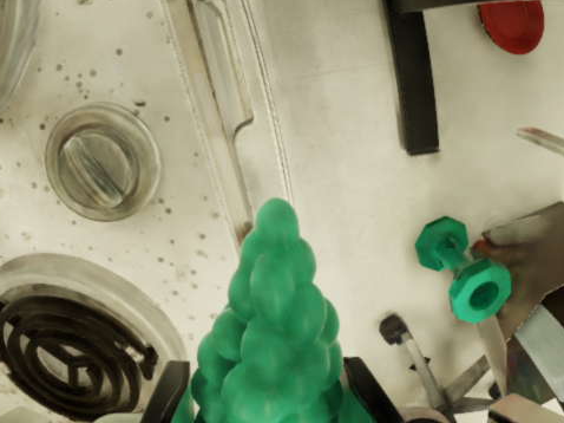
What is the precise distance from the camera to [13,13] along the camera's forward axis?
11.4 centimetres

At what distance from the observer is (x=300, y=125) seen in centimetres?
72.5

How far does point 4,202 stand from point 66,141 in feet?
0.18

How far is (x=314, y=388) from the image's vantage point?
0.08 meters

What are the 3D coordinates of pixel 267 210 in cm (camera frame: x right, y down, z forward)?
(-0.3, 0.0, 7.7)

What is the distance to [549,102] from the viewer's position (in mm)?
732

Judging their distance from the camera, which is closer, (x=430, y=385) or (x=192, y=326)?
(x=192, y=326)

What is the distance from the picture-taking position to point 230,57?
54.6 centimetres

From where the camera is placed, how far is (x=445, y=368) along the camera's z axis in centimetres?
104.4

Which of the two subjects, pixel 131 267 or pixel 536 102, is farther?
pixel 536 102

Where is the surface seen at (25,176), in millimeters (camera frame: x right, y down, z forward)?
(-119, -17, 154)

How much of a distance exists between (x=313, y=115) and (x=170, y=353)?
0.60 meters

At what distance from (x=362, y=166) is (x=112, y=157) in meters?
0.67

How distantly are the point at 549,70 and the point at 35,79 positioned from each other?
94.7 cm

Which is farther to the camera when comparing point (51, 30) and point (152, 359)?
point (152, 359)

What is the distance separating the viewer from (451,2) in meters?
0.42

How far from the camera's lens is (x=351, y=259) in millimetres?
854
